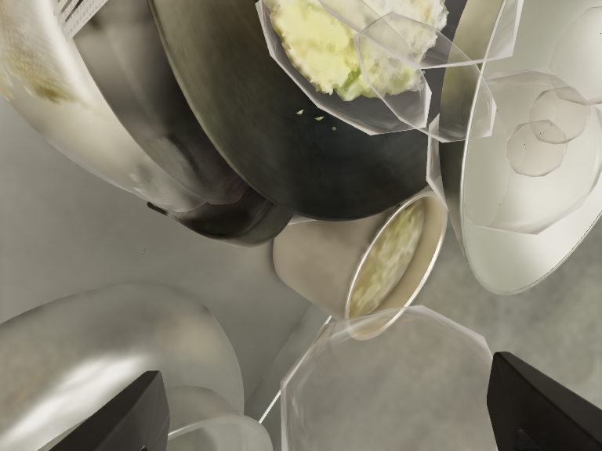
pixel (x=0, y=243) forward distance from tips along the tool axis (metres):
0.26
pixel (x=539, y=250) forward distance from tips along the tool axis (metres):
0.23
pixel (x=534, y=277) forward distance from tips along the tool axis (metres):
0.21
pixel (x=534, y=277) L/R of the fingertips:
right
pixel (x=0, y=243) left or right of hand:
left
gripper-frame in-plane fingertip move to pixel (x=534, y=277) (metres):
0.15 to the right and 0.11 down
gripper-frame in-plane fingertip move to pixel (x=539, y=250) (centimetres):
16 to the right and 10 down
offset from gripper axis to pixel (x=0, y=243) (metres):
0.22 to the left and 0.11 down
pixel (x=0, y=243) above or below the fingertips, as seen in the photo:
above
